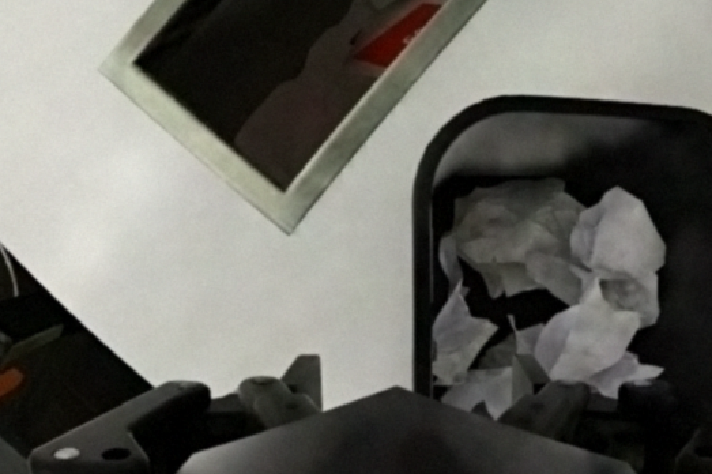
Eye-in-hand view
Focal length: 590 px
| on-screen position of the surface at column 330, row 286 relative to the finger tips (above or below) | above |
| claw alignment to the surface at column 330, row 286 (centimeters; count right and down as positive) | -5, -1 |
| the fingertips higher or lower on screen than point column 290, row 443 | higher |
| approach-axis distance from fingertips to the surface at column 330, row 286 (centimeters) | 15 |
